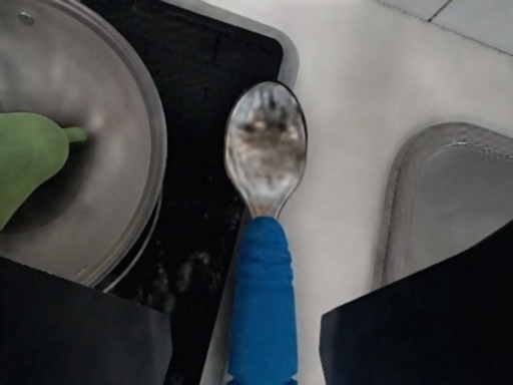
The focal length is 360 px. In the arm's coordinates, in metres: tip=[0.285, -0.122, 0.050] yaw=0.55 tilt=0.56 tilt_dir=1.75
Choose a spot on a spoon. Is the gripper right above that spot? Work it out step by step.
Spoon: at (275, 119)
Going straight down, the gripper lands at: (227, 314)
Gap right in the image ~ 0.016 m
Gap up in the image ~ 0.070 m
Image right, in the arm's axes = (cos(yaw), sin(yaw)) = (cos(0.55), sin(0.55)) = (0.853, 0.523)
Image up, in the arm's axes = (-sin(yaw), cos(yaw)) = (-0.523, 0.853)
Move = gap right * image right + gap up * image up = 0.016 * (0.853, 0.523) + 0.070 * (-0.523, 0.853) = (-0.023, 0.068) m
Goal = tip + move = (0.285, -0.122) + (-0.023, 0.068) = (0.262, -0.054) m
Length of the move = sqrt((-0.023)**2 + 0.068**2) = 0.072 m
Lined up (within 0.02 m)? 0.072 >= 0.02, so no
